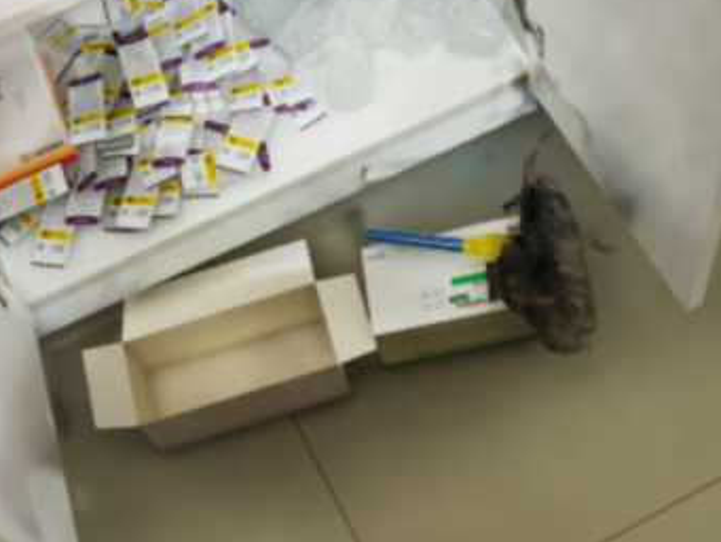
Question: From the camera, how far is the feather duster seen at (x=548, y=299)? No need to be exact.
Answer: The estimated depth of the feather duster seen at (x=548, y=299) from the camera is 4 feet.

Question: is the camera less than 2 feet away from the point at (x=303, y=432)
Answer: No.

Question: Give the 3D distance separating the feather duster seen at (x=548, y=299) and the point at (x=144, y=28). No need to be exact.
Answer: The segment joining the feather duster seen at (x=548, y=299) and the point at (x=144, y=28) has a length of 2 feet.

